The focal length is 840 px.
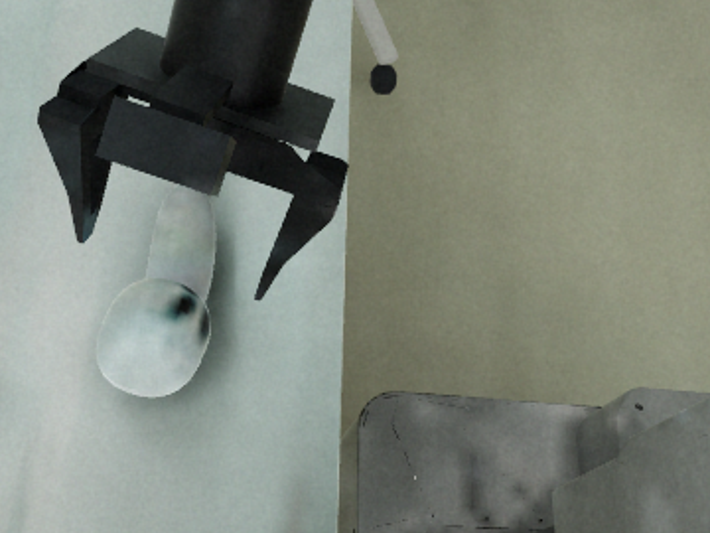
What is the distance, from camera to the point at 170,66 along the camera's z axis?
363mm

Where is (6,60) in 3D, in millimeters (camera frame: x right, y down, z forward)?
(-222, -131, 539)

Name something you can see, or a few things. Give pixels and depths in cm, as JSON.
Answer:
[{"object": "small rounded gadget", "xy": [170, 304], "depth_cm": 43.1}]

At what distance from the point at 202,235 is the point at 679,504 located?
0.335m

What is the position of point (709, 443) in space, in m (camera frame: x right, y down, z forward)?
(0.211, 0.105, 0.496)

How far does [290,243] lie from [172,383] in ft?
0.344

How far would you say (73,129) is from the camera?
36.3 cm

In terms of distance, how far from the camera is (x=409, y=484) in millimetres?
962

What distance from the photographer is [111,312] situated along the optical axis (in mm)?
433

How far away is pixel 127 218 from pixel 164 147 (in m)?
0.225

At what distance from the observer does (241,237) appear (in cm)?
51.9

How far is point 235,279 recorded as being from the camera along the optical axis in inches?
19.91

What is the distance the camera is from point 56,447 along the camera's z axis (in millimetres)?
442

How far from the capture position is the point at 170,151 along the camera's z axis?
0.295m

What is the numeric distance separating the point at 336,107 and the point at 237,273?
0.145m
